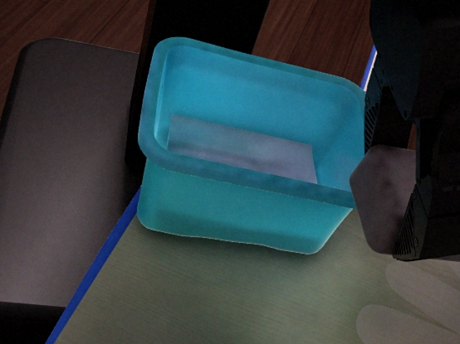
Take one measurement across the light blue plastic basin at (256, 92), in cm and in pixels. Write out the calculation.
Real size: about 16.2 cm
Opposite edges: (235, 241), (264, 58)
Size in pixels = sqrt((264 - 235)^2 + (241 - 58)^2) = 185 px
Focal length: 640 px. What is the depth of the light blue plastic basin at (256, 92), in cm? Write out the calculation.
Distance = focal length * real size / size in pixels = 640 * 16.2 / 185 = 56.0 cm
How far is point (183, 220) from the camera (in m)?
0.519
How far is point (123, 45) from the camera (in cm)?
177.3
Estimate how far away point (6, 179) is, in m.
1.011
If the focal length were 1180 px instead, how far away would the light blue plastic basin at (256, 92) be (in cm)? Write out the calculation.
Distance = focal length * real size / size in pixels = 1180 * 16.2 / 185 = 103.3 cm
